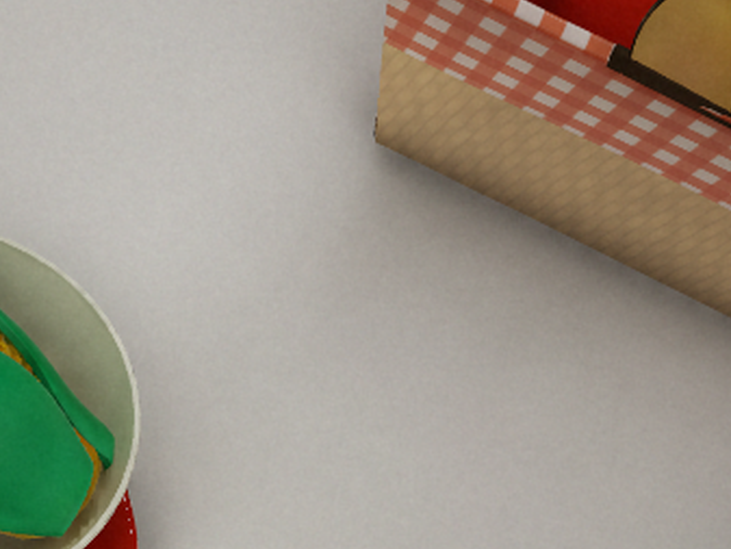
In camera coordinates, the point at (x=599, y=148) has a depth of 42.8 cm.
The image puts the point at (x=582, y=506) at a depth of 45.2 cm.
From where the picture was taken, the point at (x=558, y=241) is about 48.4 cm away.
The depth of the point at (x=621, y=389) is 47.1 cm.
